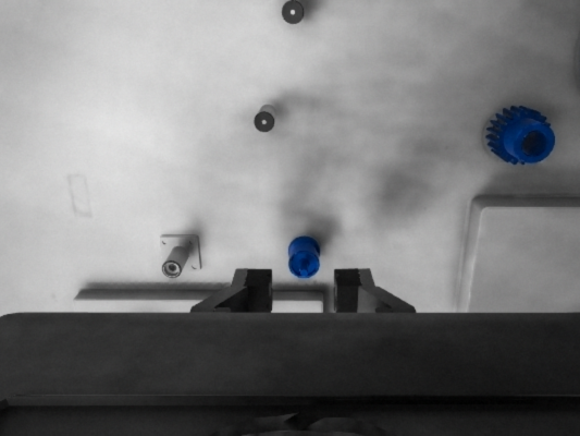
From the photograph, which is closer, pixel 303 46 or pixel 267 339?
pixel 267 339

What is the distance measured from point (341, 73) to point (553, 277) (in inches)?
5.00

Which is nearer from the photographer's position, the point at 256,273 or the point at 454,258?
the point at 256,273

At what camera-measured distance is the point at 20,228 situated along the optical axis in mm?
222

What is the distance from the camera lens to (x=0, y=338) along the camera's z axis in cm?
13.8

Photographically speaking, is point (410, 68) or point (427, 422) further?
point (410, 68)

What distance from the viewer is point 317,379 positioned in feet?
0.392

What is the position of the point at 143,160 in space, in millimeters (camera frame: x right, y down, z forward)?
(-63, -24, 208)

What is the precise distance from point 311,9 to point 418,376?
0.451 ft

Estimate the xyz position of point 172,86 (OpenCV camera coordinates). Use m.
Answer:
(-0.047, -0.053, 0.197)

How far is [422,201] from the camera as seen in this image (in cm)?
21.1

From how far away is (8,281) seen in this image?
0.233 meters

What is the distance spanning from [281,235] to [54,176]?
10.2cm

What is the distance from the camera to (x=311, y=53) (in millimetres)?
190

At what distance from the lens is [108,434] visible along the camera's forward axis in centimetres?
10.8

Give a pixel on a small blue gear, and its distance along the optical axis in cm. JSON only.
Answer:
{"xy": [506, 137], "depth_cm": 18.6}

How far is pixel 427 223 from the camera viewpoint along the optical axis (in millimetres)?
215

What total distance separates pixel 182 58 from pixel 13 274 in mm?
131
